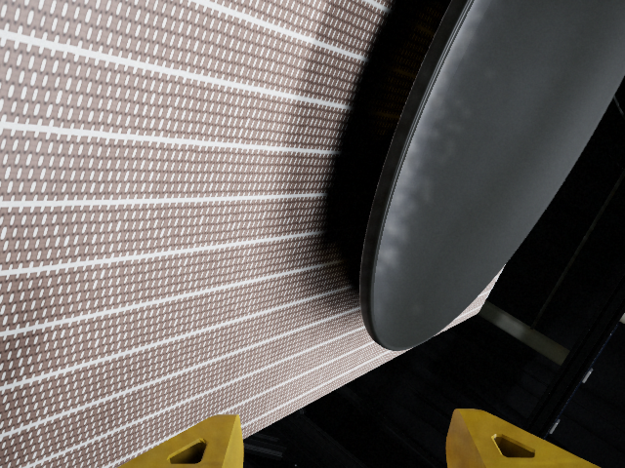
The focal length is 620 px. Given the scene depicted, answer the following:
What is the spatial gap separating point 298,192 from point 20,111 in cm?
8.4

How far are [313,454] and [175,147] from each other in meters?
1.377

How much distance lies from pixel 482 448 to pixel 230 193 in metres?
0.075

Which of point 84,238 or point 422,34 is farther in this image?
point 422,34

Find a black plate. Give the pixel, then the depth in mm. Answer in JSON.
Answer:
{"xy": [479, 190], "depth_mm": 256}

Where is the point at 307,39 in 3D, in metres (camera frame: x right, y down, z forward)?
(-0.001, -0.042, 0.134)

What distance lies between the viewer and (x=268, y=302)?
0.599ft

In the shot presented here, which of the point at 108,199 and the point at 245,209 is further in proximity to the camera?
the point at 245,209

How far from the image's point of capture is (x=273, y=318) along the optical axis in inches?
7.52

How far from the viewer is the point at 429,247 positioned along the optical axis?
233 millimetres

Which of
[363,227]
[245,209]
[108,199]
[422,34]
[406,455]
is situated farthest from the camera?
[406,455]

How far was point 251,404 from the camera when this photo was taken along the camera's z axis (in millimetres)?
211

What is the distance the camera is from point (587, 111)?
29.6 cm

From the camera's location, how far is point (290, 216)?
0.549 ft

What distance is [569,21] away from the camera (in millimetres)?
238

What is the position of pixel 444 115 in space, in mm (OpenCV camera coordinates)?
(39, -35, 184)

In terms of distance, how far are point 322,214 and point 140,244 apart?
0.068 metres

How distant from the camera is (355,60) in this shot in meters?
0.154
